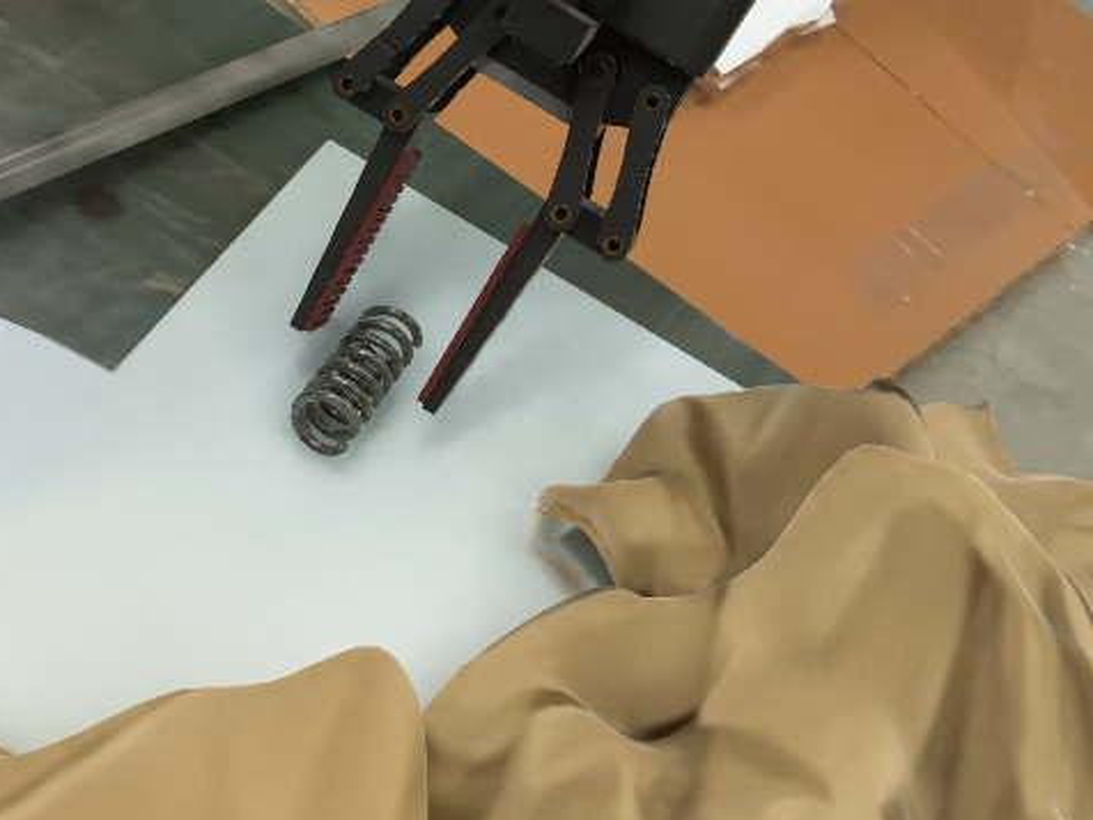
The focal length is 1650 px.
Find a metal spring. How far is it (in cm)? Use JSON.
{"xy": [382, 384], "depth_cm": 57.0}
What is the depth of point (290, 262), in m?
0.610
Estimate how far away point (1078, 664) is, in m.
0.469
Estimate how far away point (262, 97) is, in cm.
66.5
